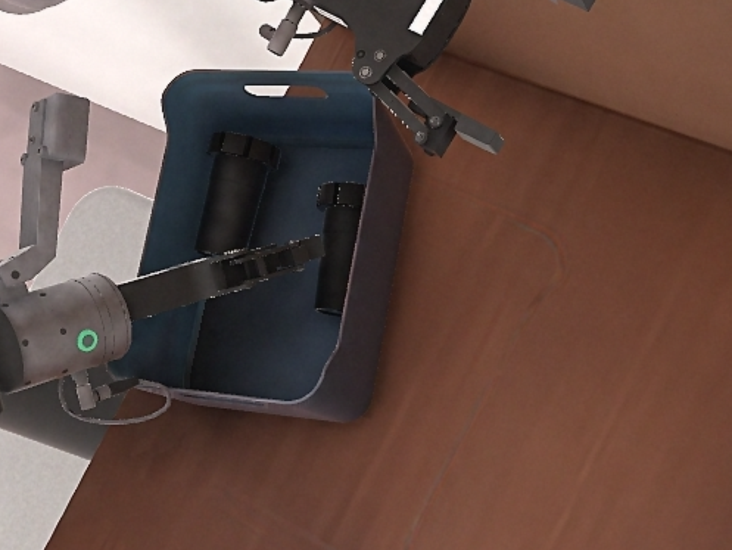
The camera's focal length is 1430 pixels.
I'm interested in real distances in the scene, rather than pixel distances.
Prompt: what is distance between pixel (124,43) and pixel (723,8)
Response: 0.975 m

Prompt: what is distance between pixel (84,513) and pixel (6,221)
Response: 1.138 m

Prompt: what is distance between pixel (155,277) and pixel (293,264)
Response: 0.095 m

